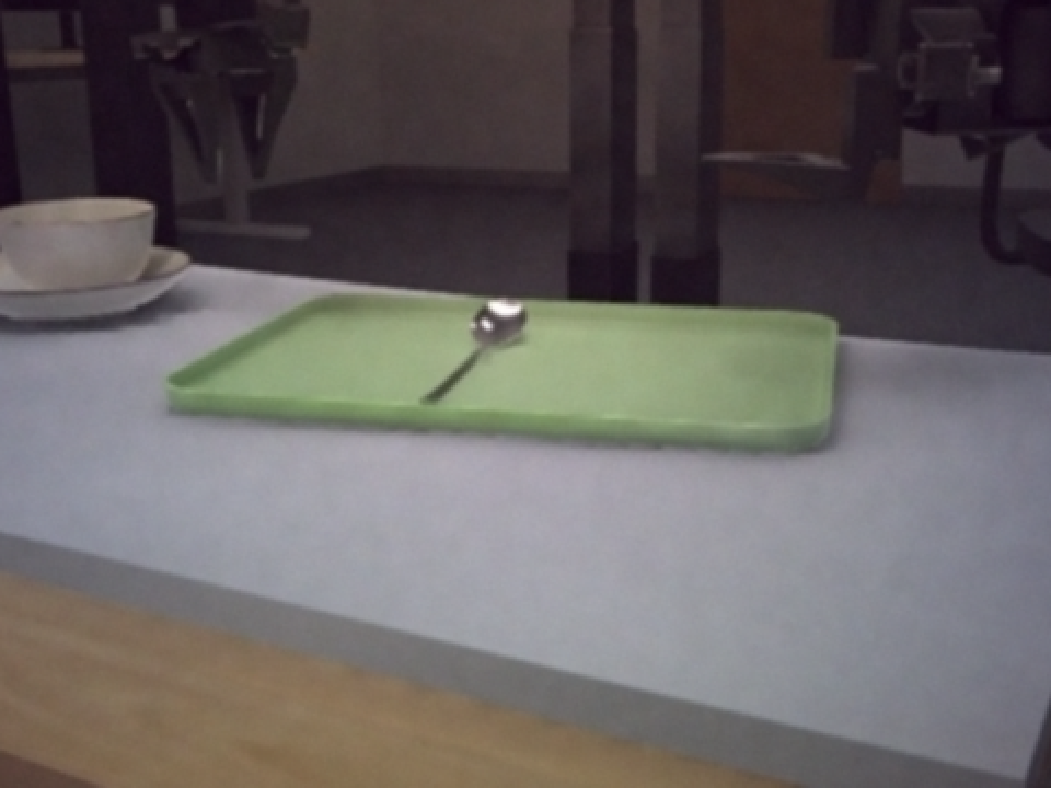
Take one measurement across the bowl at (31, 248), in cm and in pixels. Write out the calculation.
Real size ~ 10.7 cm
Opposite edges: (0, 249), (153, 237)
Apparent size = sqrt((153 - 0)**2 + (249 - 237)**2) = 153 px
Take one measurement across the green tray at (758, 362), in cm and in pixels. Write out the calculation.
Real size ~ 38.6 cm
Opposite edges: (201, 356), (834, 384)
Apparent size = sqrt((834 - 201)**2 + (384 - 356)**2) = 634 px
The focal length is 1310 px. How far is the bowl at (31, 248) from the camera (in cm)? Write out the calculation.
Depth = focal length * real size / apparent size = 1310 * 10.7 / 153 = 91.6 cm
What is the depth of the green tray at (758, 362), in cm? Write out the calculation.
Depth = focal length * real size / apparent size = 1310 * 38.6 / 634 = 79.8 cm
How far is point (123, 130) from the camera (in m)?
1.952
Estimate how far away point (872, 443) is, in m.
0.676
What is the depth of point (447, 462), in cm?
65.4
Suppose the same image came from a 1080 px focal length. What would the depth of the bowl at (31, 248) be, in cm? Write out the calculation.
Depth = focal length * real size / apparent size = 1080 * 10.7 / 153 = 75.5 cm
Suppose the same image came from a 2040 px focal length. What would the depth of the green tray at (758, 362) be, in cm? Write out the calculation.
Depth = focal length * real size / apparent size = 2040 * 38.6 / 634 = 124.2 cm
